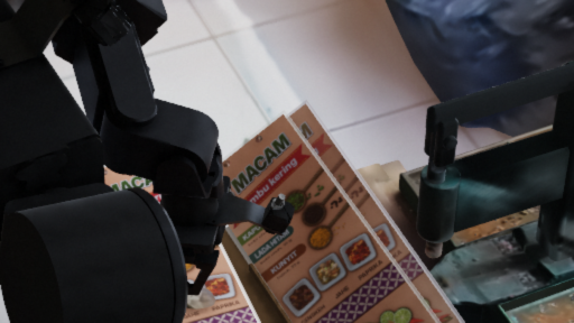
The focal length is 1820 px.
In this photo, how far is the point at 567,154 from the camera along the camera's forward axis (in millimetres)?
1852

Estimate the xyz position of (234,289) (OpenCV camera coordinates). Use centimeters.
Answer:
(-5.6, 13.8, 196.2)

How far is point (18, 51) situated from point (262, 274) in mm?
596

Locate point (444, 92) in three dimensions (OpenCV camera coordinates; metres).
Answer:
(0.271, -0.119, 3.133)

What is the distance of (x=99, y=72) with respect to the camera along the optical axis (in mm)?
1808

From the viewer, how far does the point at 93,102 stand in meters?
1.81

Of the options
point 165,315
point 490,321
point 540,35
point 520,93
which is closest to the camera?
point 165,315

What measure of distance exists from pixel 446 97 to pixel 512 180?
1.30 m

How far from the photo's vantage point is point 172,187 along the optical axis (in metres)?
1.79

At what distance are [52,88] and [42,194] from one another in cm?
9.6

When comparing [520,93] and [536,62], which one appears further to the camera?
[536,62]

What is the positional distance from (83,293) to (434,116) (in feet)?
1.76

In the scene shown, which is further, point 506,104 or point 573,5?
point 573,5

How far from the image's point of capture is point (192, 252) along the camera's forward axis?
184.2 cm

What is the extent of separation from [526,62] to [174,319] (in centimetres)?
176.0

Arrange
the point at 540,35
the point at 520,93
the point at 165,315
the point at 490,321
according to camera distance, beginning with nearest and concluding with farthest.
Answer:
the point at 165,315 → the point at 520,93 → the point at 490,321 → the point at 540,35

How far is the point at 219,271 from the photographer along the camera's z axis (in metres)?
1.98

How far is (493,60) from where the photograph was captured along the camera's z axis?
3037 millimetres

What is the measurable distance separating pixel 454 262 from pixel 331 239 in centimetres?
13.5

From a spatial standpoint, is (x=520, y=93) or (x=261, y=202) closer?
(x=520, y=93)

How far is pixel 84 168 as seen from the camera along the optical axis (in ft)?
4.64

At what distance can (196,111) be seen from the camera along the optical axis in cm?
180.3

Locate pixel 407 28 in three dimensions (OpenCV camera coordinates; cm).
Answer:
(20.8, -23.0, 314.9)
